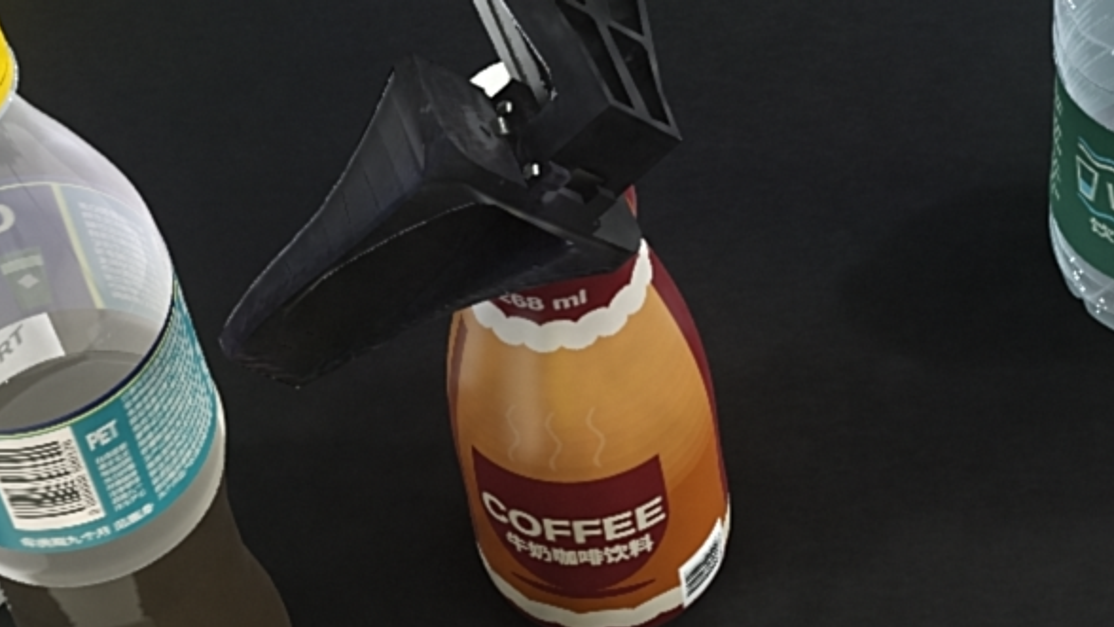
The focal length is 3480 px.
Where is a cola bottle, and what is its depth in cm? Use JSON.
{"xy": [88, 476], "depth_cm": 68.6}
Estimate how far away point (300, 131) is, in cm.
91.5
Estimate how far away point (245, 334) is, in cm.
62.7
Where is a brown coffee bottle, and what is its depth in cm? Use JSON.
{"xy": [612, 413], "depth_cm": 74.9}
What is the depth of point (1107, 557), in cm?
82.6
